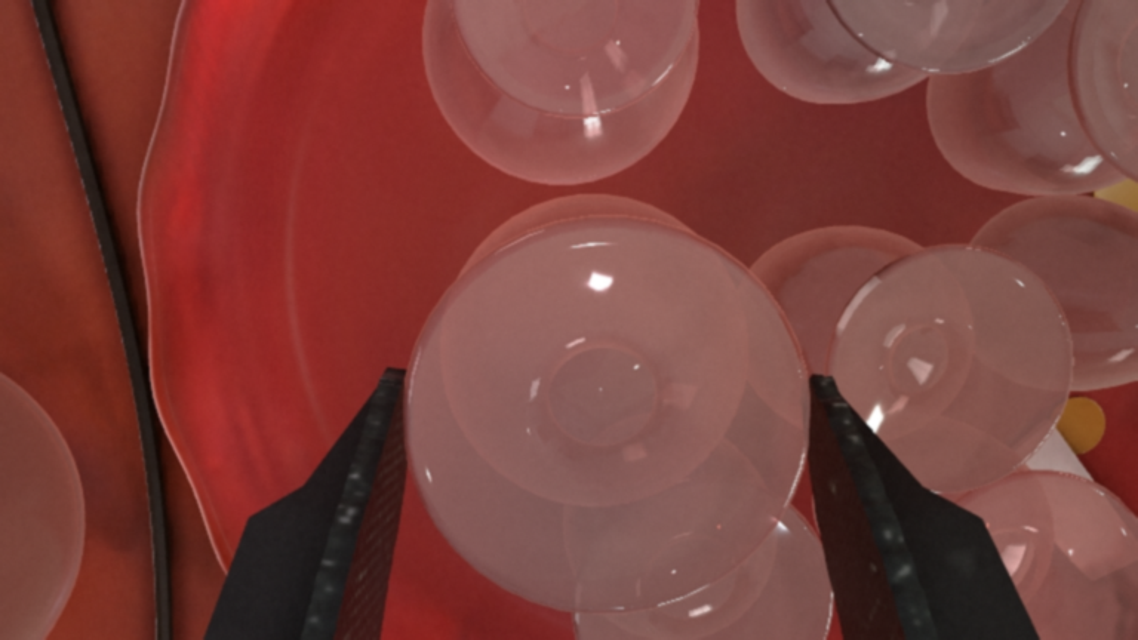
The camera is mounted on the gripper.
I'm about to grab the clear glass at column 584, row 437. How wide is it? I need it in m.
0.059
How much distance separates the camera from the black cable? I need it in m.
0.259
